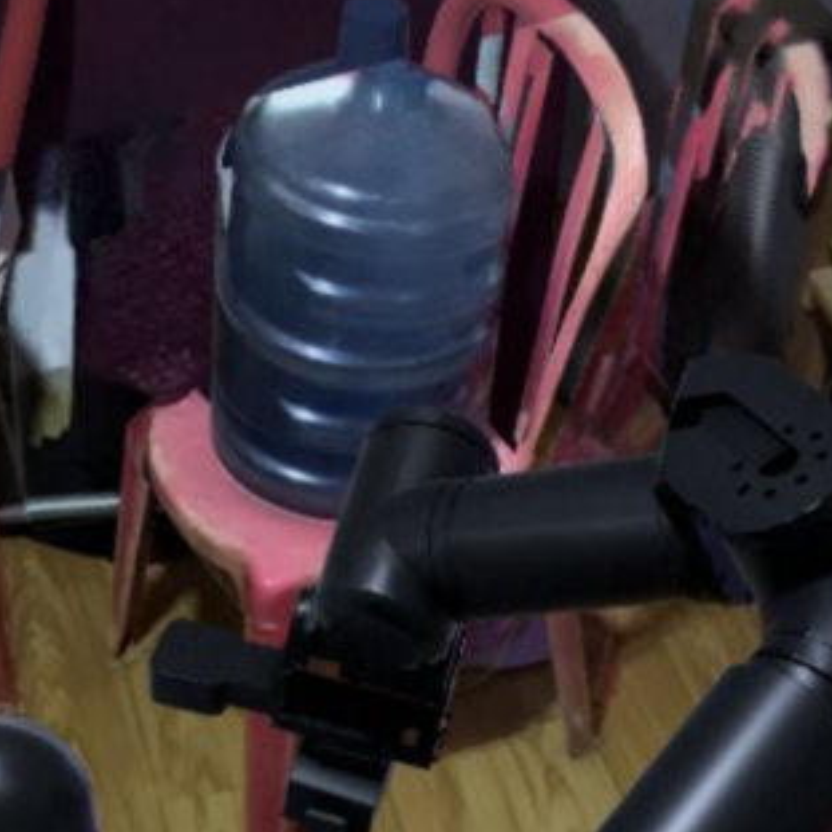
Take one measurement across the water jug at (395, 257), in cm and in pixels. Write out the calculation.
True size: about 26.3 cm
Endpoints: (214, 252), (497, 261)
Apparent size = sqrt((497 - 214)^2 + (261 - 252)^2) = 283 px
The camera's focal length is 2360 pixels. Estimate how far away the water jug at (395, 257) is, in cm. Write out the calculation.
Distance = focal length * true size / apparent size = 2360 * 26.3 / 283 = 219.3 cm
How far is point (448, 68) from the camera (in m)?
2.286
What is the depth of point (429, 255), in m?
2.109
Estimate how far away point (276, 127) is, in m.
2.129
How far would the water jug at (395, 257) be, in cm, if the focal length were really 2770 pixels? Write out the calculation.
Distance = focal length * true size / apparent size = 2770 * 26.3 / 283 = 257.4 cm
